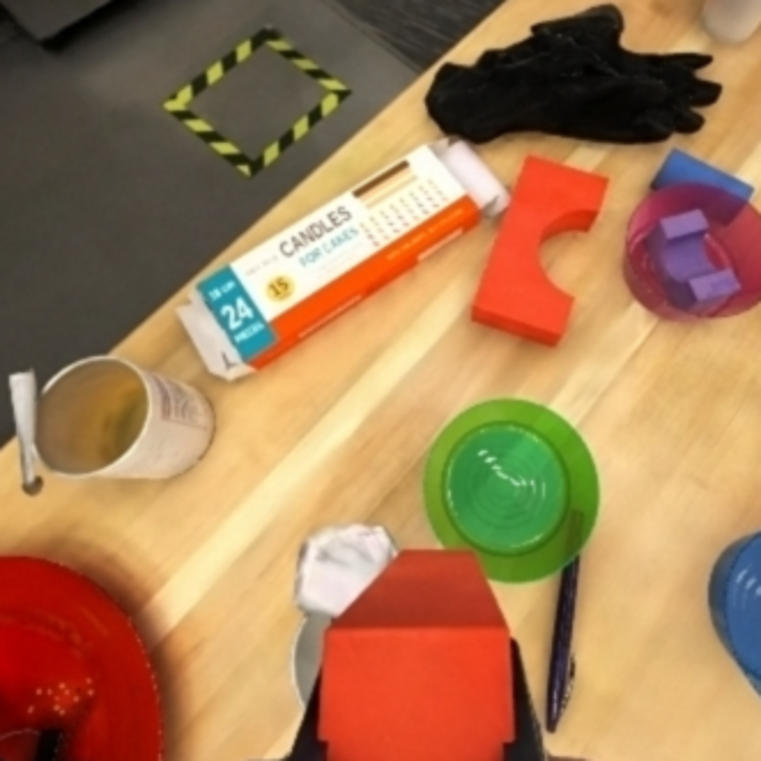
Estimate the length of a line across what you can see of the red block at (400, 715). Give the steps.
True span: about 3.5 cm
Opposite edges: (320, 715), (512, 715)
Apparent span = 512 - 320 = 192 px
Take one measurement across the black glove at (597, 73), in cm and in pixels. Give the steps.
True span: about 24.6 cm
Opposite edges: (436, 73), (692, 73)
Apparent span = 692 - 436 = 256 px
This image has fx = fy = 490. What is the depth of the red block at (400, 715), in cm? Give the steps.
Depth = focal length * true span / apparent span = 490 * 3.5 / 192 = 8.9 cm
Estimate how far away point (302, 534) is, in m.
0.366
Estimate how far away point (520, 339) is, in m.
0.412
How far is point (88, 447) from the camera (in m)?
0.348
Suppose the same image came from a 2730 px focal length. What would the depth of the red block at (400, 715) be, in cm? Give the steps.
Depth = focal length * true span / apparent span = 2730 * 3.5 / 192 = 49.8 cm
